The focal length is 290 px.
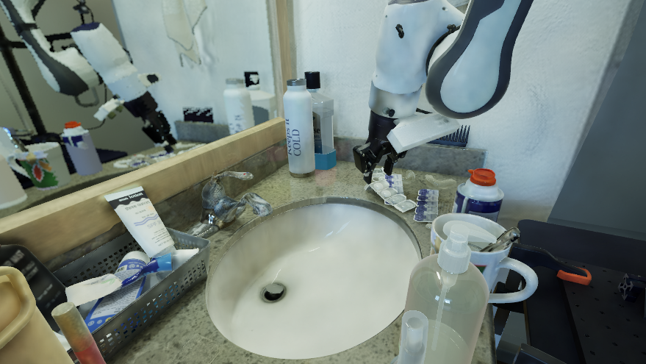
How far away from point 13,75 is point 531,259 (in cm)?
73.2

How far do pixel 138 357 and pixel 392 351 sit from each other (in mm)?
301

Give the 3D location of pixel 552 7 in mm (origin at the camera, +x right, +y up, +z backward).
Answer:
(468, 352, -618)

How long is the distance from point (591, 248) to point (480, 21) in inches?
18.02

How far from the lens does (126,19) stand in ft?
1.494

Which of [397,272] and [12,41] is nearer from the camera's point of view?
[12,41]

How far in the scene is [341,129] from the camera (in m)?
0.914

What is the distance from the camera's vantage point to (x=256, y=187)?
766 millimetres

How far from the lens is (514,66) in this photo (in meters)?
0.677

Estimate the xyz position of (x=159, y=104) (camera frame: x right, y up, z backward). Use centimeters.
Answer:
(-28.7, 13.4, -52.0)

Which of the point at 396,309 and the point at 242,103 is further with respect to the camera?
the point at 242,103

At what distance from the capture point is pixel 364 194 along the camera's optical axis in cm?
71.1

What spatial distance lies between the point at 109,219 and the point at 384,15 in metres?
0.521

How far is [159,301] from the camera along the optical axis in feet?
1.244

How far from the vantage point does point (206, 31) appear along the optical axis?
1.951ft

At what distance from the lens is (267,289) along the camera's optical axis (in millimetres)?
622

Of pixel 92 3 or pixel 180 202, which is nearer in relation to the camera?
pixel 92 3
